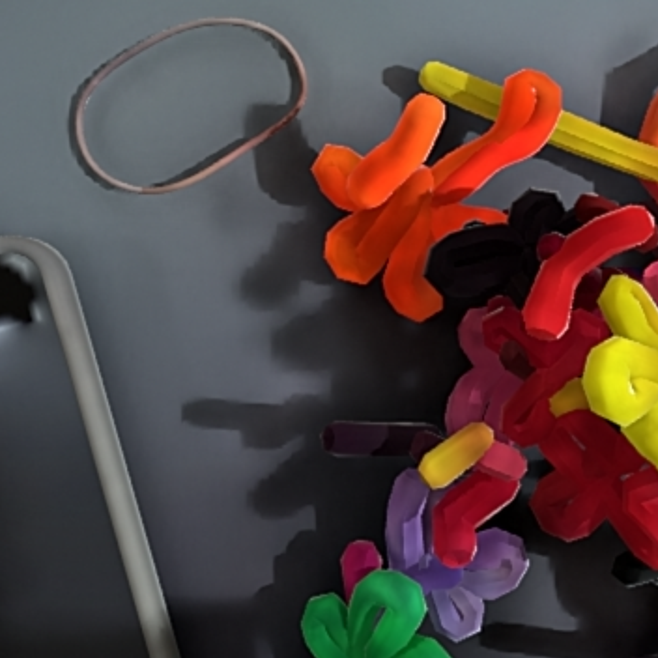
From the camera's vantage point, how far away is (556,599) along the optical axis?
0.570 feet

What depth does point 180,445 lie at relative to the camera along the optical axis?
16.9cm

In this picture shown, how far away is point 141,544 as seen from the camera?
0.161 m

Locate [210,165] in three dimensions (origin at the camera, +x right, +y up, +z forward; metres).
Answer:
(-0.024, 0.034, 0.167)

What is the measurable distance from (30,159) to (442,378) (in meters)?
0.095

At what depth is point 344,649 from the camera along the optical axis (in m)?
0.161

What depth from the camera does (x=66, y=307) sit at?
0.514 ft

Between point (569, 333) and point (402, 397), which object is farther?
point (402, 397)

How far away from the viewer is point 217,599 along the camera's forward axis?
0.171 meters

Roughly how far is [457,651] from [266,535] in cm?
4.8

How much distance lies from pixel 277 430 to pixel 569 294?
71 mm

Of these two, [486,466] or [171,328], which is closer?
[486,466]

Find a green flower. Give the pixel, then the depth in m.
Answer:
(343,647), 0.161 m

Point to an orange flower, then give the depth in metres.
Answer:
(417, 208), 0.155 metres

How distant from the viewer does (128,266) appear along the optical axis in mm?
167

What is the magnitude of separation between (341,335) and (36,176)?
6.9 centimetres

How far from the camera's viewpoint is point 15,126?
6.50 inches

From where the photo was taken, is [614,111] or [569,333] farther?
[614,111]

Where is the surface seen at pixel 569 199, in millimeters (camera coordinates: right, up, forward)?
(54, 29, 170)
